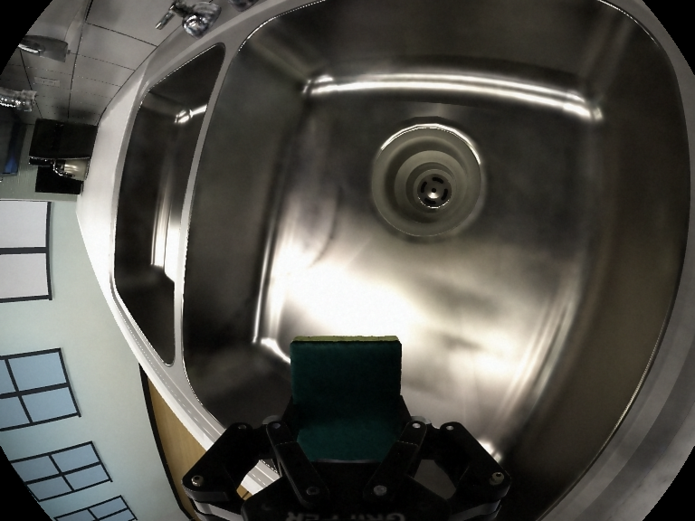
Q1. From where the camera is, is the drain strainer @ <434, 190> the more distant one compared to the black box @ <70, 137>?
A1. No

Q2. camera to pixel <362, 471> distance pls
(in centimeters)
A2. Approximately 9.5 centimeters.

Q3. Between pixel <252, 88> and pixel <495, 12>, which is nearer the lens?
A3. Pixel <495, 12> is closer to the camera.

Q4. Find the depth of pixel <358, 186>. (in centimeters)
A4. Estimated at 28.0 centimeters.

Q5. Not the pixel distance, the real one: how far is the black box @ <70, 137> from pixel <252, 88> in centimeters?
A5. 132.8 centimeters or so.

